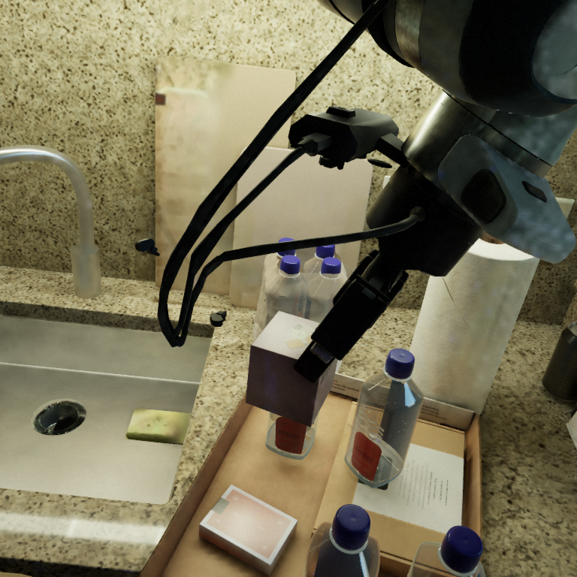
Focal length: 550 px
Q: what depth is the point at <139, 517> at
[a] 25.3 in
[b] 16.3 in
A: [a]
Q: Which is more close to camera, the sponge at <143, 422> or the water bottle at <380, 401>?
[a] the water bottle
[b] the sponge
A: [a]
Q: depth from camera for the point at <371, 179>
[a] 37.1 in
[b] 120.8 in
[c] 66.9 in
A: [a]
Q: Distance from the point at <139, 517> to the sponge at <143, 422>?
[a] 6.0 in
[b] 12.7 in
[c] 8.7 in
[d] 18.5 in
A: [b]
Q: Looking from the camera, how much further away is the point at <26, 77> than the point at <524, 524>?
[a] 5.3 in
[b] 8.3 in
A: [b]
Q: Distance of the point at <73, 328> from the lens?
[a] 39.6 in
[b] 67.4 in
A: [a]
Q: Please tell me the depth of the point at <219, 396> as seen from the camera.
[a] 8.1 in
[b] 32.7 in
[c] 16.3 in
A: [b]
Q: What's the distance from my viewpoint to the point at <7, 149>?
[a] 32.4 in
[b] 20.7 in
[c] 50.7 in
[d] 79.3 in
A: [a]
